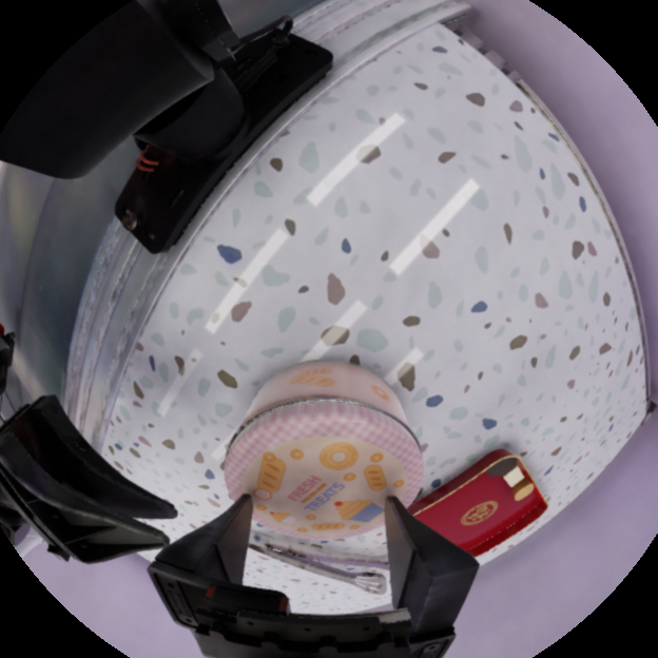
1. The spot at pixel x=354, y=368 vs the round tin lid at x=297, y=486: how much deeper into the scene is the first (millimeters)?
About 50 mm.
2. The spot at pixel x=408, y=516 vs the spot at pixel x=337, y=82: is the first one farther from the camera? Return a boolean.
False
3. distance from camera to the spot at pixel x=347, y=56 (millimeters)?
About 133 mm.
